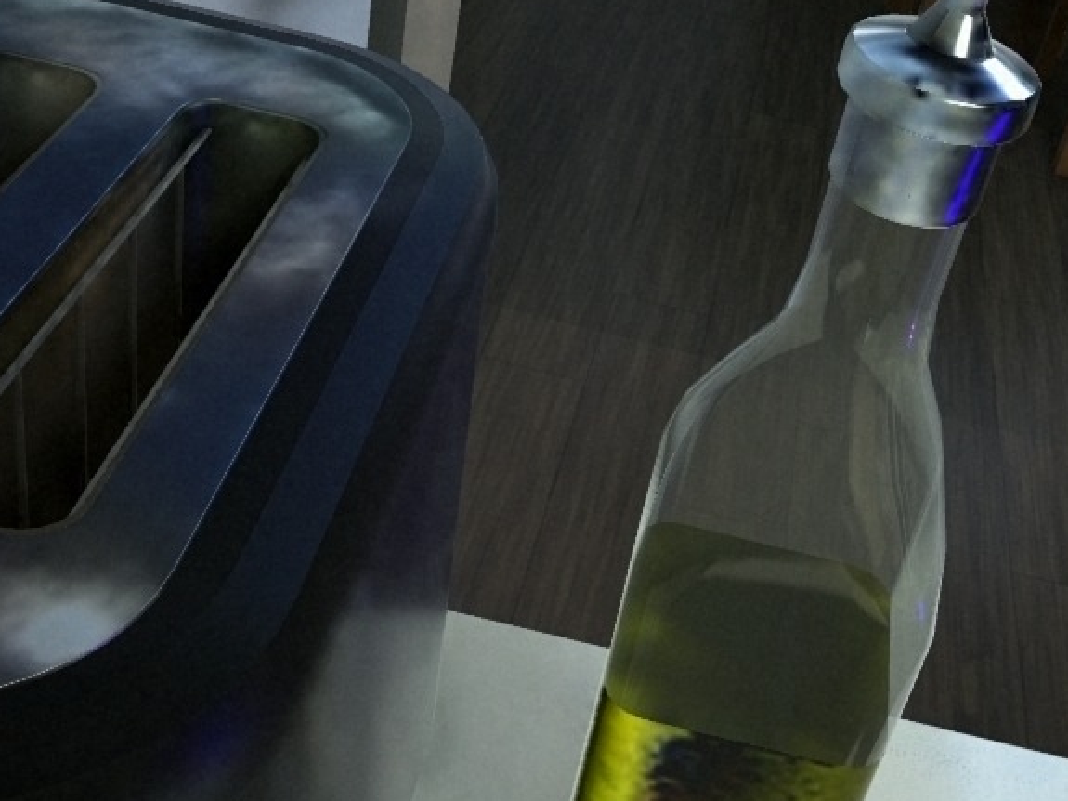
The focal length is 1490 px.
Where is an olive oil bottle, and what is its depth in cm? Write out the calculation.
Location: (766, 458)
Edges: (643, 510), (939, 585)
Size in pixels = sqrt((939 - 643)**2 + (585 - 510)**2) = 305 px
Actual size ~ 5.5 cm
Distance = focal length * actual size / size in pixels = 1490 * 5.5 / 305 = 26.9 cm
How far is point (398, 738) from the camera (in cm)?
34.0
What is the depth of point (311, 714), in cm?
22.2
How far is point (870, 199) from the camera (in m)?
0.237
